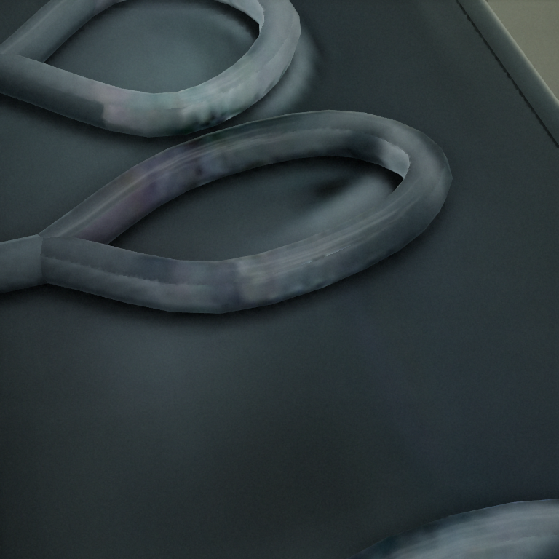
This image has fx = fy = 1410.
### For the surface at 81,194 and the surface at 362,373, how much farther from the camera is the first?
6.7 cm

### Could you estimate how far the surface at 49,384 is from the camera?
34.1 cm

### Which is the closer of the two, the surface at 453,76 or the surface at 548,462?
the surface at 548,462

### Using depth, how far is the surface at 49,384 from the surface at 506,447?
11.1 cm

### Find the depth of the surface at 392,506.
30.1 cm

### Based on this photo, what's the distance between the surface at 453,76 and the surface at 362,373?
13.2 cm

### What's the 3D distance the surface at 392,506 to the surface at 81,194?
14.7 cm

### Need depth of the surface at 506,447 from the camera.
31.1 cm

